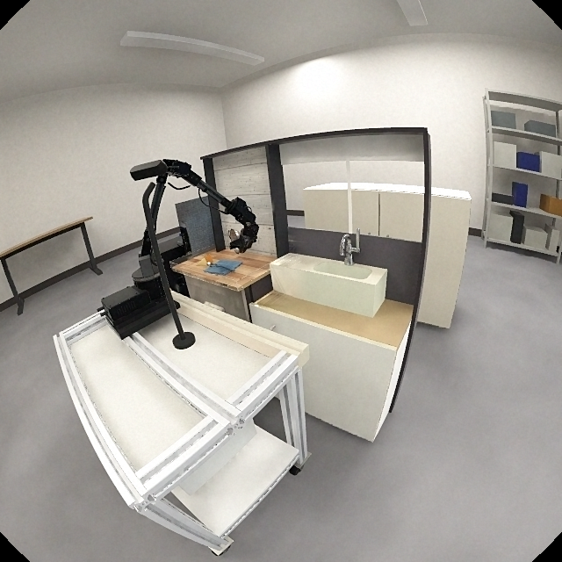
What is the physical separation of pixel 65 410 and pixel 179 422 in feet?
3.500

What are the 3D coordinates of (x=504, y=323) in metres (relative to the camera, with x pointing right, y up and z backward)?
(1.314, -0.250, -1.114)

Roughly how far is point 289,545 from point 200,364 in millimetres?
569

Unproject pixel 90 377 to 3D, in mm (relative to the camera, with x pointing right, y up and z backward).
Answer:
(-458, -231, -475)

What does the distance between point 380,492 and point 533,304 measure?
5.488 feet

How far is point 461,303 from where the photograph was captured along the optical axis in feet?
4.531

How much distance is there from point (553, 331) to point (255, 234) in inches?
70.42

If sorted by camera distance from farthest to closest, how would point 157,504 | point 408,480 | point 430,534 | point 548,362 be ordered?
point 548,362 → point 408,480 → point 430,534 → point 157,504

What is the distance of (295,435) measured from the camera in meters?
0.557

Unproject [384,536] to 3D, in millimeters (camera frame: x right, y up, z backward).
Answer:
(278, -688, -416)

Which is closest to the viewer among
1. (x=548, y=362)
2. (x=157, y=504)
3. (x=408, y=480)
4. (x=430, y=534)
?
(x=157, y=504)

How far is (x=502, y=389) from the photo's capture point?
29.49 inches

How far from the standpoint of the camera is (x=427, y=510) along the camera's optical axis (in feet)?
1.472

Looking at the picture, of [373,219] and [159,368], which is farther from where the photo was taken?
[373,219]

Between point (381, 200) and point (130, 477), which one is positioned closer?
point (130, 477)

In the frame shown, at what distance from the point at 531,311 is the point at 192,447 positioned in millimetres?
1975

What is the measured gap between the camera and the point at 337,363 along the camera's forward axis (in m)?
0.655

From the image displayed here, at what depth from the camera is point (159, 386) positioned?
1.505 ft

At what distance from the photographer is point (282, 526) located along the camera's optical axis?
49.3cm

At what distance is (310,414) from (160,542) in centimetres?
69.6

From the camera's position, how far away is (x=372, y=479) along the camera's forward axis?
59.6 centimetres

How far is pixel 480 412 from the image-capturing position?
0.698 metres
